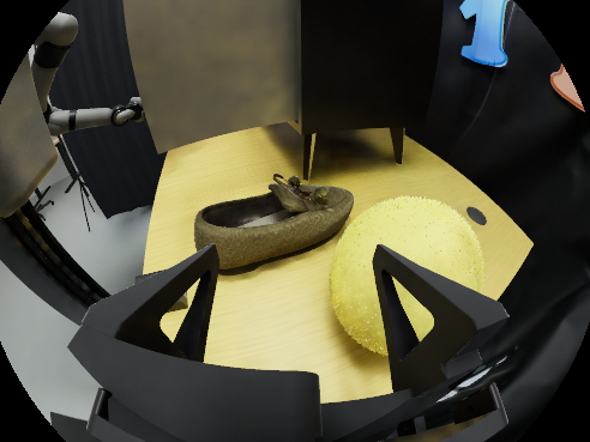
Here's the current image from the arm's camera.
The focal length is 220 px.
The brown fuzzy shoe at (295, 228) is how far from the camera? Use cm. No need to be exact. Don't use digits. twenty-six centimetres
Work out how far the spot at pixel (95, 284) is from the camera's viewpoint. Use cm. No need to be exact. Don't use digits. thirty-eight centimetres
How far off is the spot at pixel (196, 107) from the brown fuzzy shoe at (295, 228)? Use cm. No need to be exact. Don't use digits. twenty-three centimetres
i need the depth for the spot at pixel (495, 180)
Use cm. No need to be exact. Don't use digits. forty-four centimetres
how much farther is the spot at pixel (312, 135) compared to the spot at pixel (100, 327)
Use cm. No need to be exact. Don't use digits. thirty-five centimetres
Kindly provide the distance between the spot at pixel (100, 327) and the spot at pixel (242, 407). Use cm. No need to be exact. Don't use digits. four centimetres
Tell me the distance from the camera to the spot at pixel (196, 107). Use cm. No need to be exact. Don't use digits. twenty-seven centimetres
